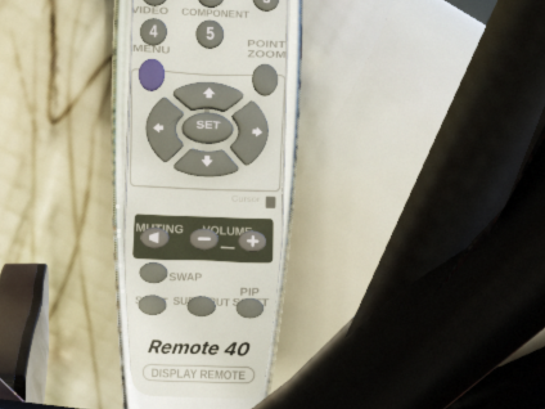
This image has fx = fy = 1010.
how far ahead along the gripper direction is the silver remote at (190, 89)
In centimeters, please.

8.7 centimetres

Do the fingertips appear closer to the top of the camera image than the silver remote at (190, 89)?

No

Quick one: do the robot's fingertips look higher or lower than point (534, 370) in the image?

Higher

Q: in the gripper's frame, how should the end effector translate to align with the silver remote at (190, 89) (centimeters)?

Left 0.6 centimetres, up 1.7 centimetres

